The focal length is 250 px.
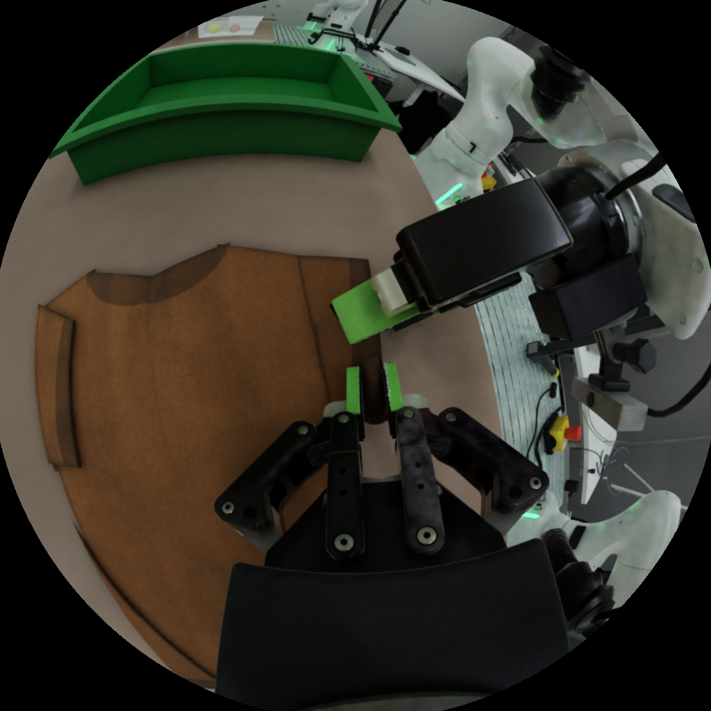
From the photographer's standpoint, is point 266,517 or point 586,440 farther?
point 586,440

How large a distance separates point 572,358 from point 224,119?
0.98 m

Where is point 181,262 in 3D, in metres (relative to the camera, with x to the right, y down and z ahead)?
(-0.133, -0.071, 0.152)

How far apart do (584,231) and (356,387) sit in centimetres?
14.3

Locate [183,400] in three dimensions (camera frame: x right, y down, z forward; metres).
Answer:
(-0.115, 0.030, 0.140)

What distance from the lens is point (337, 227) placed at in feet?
0.70

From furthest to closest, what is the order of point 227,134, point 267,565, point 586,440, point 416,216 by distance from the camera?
point 586,440 > point 416,216 > point 227,134 > point 267,565

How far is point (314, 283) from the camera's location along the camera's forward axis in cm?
18.3

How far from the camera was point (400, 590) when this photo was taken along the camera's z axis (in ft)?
0.08

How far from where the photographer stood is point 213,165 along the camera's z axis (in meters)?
0.17

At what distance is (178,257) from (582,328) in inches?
10.54

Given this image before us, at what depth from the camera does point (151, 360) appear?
0.443 feet

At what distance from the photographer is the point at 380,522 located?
7.2 cm

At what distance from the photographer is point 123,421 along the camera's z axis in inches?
4.66

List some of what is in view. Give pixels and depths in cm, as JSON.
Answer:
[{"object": "emergency stop button", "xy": [553, 437], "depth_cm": 48.3}, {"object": "tub", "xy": [287, 112], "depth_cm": 15.2}]

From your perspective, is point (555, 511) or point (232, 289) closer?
point (232, 289)

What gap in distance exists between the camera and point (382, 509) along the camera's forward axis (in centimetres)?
7.6

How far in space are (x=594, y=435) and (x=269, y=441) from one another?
38.15 inches
